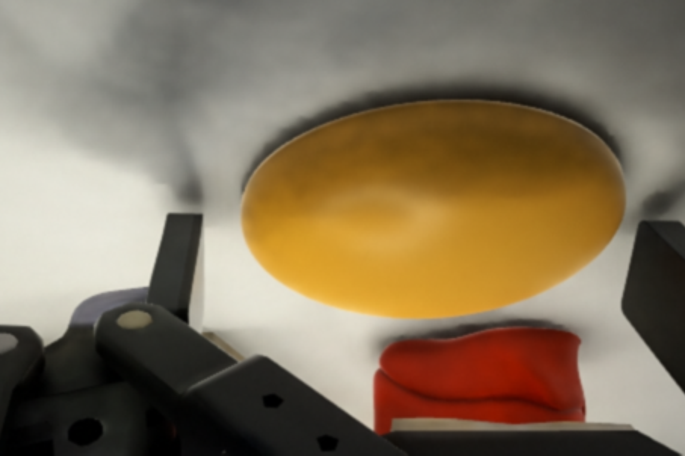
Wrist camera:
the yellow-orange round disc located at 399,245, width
6.7 cm
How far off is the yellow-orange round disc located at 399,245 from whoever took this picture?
Maybe 13.3 cm.
